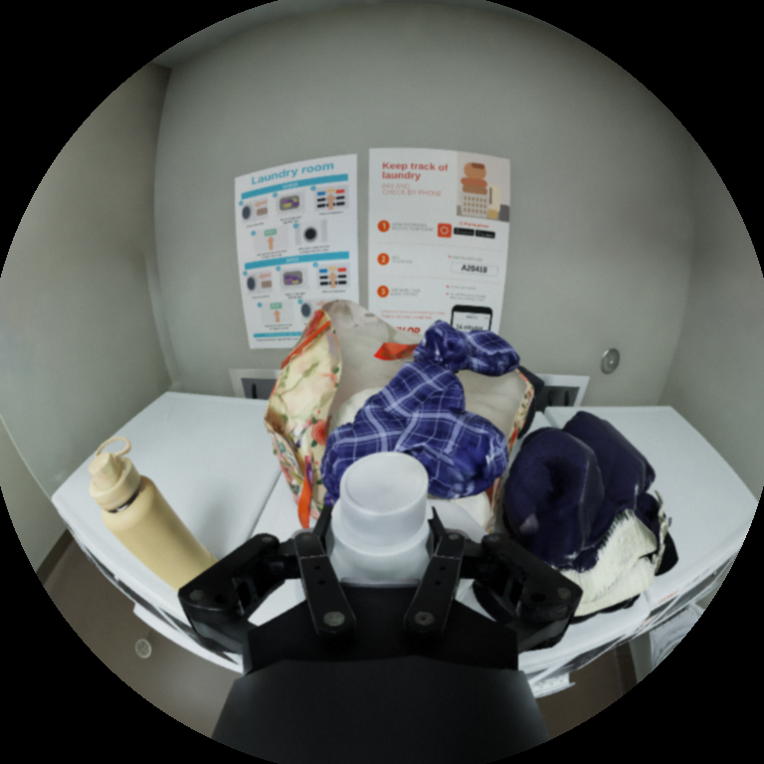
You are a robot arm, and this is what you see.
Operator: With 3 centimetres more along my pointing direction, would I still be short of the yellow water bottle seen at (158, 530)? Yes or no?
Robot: Yes.
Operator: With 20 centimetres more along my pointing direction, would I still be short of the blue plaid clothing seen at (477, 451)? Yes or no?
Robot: No.
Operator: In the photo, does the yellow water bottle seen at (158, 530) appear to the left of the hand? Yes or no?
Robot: Yes.
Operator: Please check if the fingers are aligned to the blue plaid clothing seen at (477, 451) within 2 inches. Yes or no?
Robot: No.
